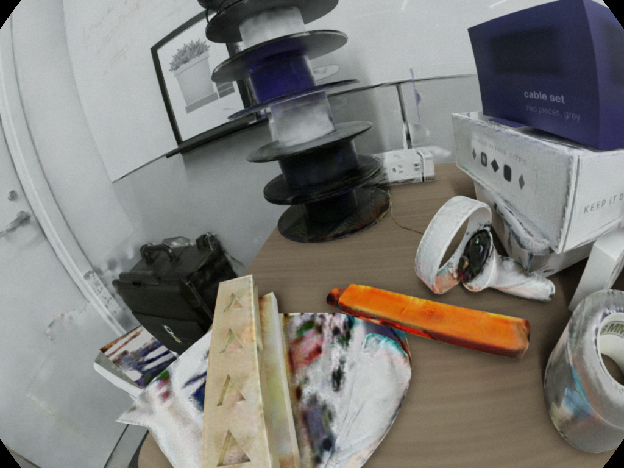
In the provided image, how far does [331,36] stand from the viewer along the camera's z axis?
0.257 meters

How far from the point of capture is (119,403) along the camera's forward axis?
776 millimetres

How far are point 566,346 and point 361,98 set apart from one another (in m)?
0.551

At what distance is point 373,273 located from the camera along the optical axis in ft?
0.925

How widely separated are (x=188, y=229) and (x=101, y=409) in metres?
0.955

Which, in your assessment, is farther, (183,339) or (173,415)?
(183,339)

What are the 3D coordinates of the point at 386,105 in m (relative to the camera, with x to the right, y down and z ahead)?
(0.162, -0.280, 0.495)

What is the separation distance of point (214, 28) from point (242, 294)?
13.31 inches

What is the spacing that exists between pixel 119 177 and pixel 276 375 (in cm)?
101.9

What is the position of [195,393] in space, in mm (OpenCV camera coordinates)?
(-108, 148, 190)

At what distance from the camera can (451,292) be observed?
0.222m

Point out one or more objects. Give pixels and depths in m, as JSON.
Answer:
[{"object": "wooden block", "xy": [245, 393], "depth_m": 0.140}, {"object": "filament spool", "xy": [270, 16], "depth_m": 0.247}, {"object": "white ring", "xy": [473, 264], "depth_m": 0.200}]

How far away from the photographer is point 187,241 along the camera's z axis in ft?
2.895

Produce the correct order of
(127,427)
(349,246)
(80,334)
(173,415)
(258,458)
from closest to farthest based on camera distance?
(258,458)
(173,415)
(349,246)
(80,334)
(127,427)

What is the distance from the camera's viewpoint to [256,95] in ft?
1.068

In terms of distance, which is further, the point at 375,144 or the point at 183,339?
the point at 183,339

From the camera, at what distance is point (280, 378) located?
0.179 metres

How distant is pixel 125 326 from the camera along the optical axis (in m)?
0.826
